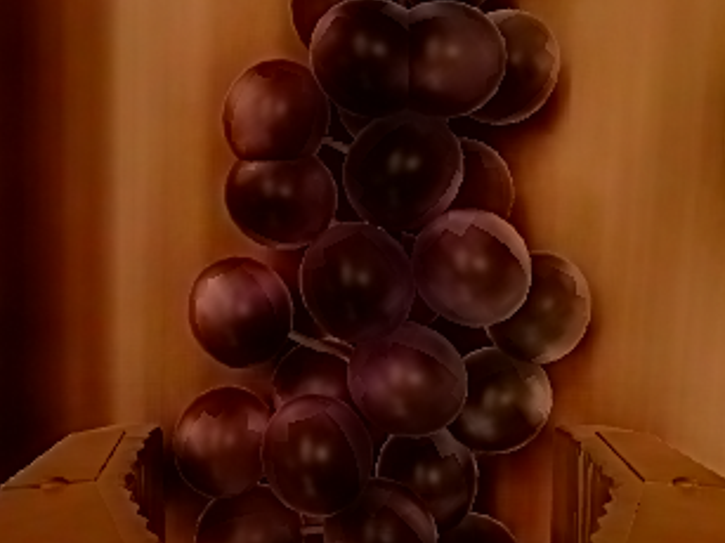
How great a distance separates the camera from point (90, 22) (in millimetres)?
168

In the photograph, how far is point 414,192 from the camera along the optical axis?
145 mm

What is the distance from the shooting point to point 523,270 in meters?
0.150

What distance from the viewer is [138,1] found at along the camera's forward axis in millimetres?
168

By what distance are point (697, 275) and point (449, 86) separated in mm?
60

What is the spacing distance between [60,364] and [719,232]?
0.109 metres

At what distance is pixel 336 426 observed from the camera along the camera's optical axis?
0.154m

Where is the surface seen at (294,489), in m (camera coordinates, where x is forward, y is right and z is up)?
(0.154, -0.010, -0.030)

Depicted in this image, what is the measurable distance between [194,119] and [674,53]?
76 millimetres

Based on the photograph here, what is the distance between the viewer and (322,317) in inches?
5.95

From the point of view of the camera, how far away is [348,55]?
14.2cm

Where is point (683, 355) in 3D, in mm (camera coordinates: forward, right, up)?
(180, 52, -14)

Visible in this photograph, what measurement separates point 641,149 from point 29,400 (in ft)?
0.351

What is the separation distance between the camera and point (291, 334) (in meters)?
0.168

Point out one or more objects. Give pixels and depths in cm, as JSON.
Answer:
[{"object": "dark purple grapes", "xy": [482, 62], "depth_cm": 14.3}]
